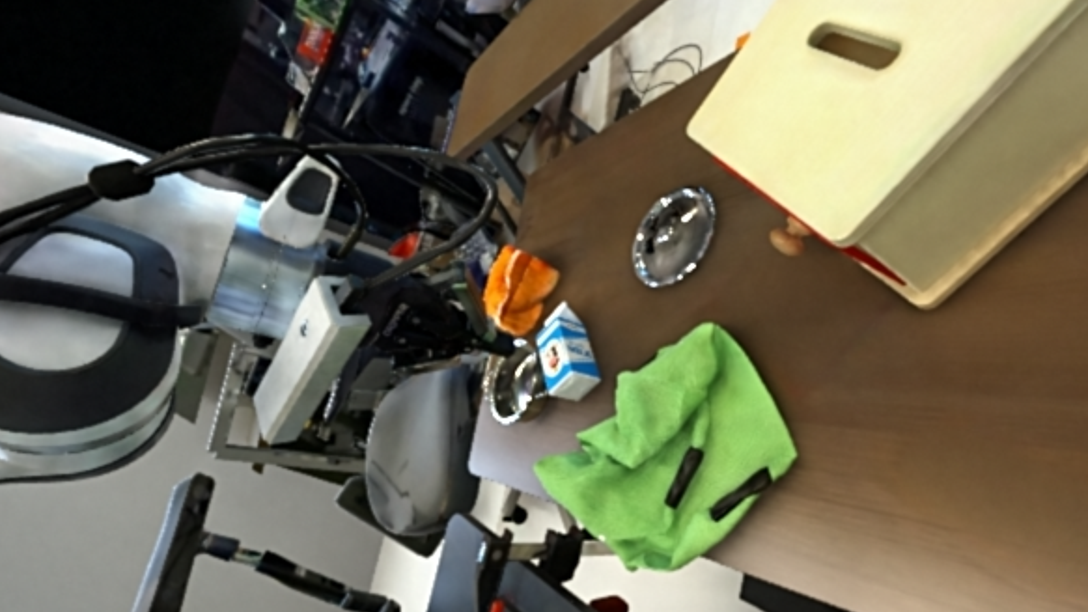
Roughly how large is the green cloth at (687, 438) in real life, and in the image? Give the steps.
True size ≈ 18.8 cm
Edge pixels: (593, 535), (755, 369)
Size in the image = √((755 − 593)² + (535 − 369)²) = 232 px
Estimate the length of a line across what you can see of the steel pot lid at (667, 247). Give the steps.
True size ≈ 9.6 cm
Edge pixels: (649, 284), (697, 187)
Size in the image = √((697 − 649)² + (284 − 187)²) = 108 px
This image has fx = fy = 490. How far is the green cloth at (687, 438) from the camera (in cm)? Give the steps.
Distance from the camera = focal length × true size ÷ size in the image = 490 × 18.8 ÷ 232 = 39.7 cm
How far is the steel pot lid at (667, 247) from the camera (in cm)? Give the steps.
Distance from the camera = focal length × true size ÷ size in the image = 490 × 9.6 ÷ 108 = 43.6 cm
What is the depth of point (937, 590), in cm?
24.8
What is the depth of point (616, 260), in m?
0.52
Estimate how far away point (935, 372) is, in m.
0.27
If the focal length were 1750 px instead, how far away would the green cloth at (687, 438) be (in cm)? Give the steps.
Distance from the camera = focal length × true size ÷ size in the image = 1750 × 18.8 ÷ 232 = 141.8 cm
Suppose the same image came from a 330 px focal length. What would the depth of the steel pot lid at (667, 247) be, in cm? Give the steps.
Distance from the camera = focal length × true size ÷ size in the image = 330 × 9.6 ÷ 108 = 29.3 cm
